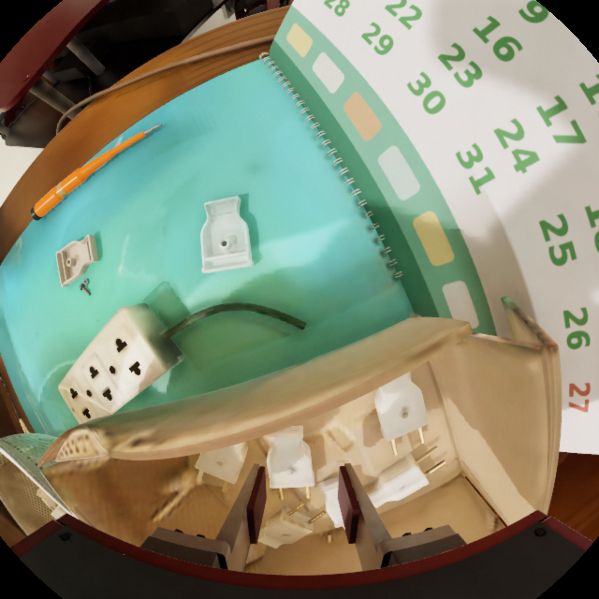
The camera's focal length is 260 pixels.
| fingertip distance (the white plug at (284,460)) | 1.9cm. |
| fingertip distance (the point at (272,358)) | 7.6cm. |
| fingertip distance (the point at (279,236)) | 14.1cm. |
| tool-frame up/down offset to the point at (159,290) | 11.0cm up. |
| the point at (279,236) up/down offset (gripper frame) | 14.0cm up. |
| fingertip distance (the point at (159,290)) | 14.2cm. |
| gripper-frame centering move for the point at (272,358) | 1.7cm left, 7.1cm up. |
